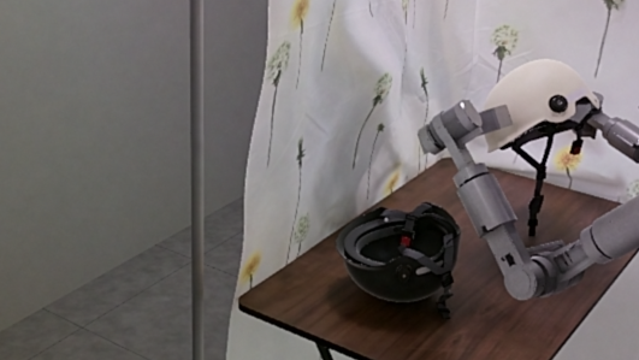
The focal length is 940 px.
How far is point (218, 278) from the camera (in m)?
3.50
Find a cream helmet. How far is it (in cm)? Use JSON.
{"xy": [545, 89], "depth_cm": 193.9}
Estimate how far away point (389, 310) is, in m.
1.95
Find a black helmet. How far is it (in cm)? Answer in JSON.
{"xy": [378, 254], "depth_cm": 203.0}
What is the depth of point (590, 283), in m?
2.06
